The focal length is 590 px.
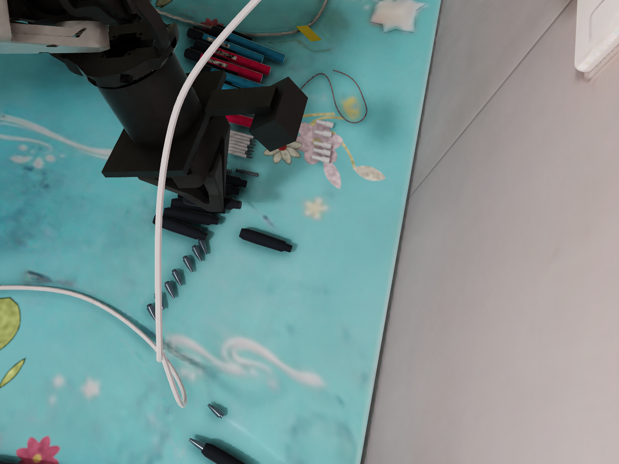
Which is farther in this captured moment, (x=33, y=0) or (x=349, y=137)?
(x=349, y=137)

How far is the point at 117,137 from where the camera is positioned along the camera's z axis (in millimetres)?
574

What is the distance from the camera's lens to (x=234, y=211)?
570 mm

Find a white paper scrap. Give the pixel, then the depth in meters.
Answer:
(390, 12), 0.707 meters

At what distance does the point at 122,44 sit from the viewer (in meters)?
0.397

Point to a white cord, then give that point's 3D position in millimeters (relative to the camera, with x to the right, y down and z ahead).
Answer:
(160, 196), at (-82, -20, 326)

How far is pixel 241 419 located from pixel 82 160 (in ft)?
0.922

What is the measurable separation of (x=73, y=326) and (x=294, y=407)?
0.200 m

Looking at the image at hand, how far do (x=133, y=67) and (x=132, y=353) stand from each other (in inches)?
9.78

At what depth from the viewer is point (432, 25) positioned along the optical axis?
2.350 feet

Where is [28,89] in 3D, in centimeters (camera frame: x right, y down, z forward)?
(-27.3, -13.9, 57.5)

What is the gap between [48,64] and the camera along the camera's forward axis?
0.589 metres

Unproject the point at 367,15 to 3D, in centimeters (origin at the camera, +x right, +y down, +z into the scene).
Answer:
(6.8, -25.7, 70.1)

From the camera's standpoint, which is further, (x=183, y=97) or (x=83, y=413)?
(x=83, y=413)

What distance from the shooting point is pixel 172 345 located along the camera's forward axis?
1.674ft

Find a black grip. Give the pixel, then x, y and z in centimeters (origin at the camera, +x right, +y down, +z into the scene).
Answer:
(191,232), at (-10.8, 0.1, 54.1)

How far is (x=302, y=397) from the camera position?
51.6cm

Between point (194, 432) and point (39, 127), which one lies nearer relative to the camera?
point (194, 432)

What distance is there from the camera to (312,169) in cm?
60.5

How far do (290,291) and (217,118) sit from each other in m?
0.182

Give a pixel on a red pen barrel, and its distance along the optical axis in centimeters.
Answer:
(241, 72), 62.1 centimeters
